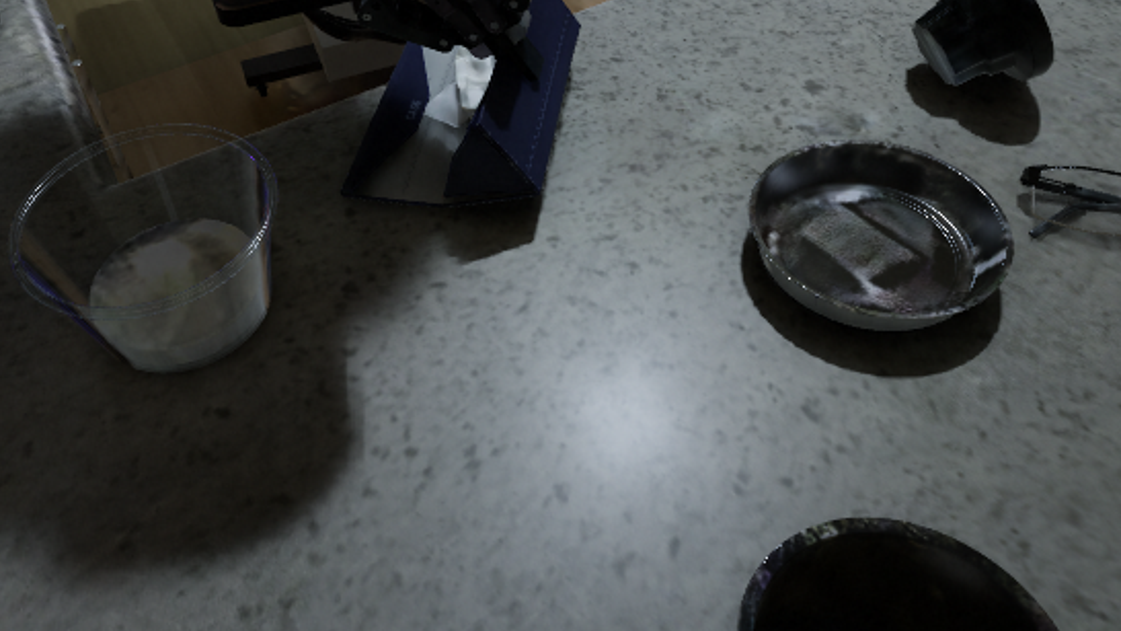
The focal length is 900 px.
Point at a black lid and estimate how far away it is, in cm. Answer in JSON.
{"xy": [957, 44], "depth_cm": 55.7}
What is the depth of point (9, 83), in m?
0.652
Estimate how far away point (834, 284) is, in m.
0.487
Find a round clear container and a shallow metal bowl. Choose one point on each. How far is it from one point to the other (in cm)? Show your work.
Round clear container: pixel (161, 260), depth ≈ 50.6 cm
Shallow metal bowl: pixel (869, 235), depth ≈ 50.8 cm
Gap in the image plane ≈ 39.8 cm
Depth gap = 50.8 - 50.6 = 0.2 cm
Straight-line distance = sqrt(gap in the image plane^2 + depth gap^2) = sqrt(39.8^2 + 0.2^2) = 39.8 cm
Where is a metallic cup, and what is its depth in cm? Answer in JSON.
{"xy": [855, 627], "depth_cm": 37.3}
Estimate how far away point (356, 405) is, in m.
0.459
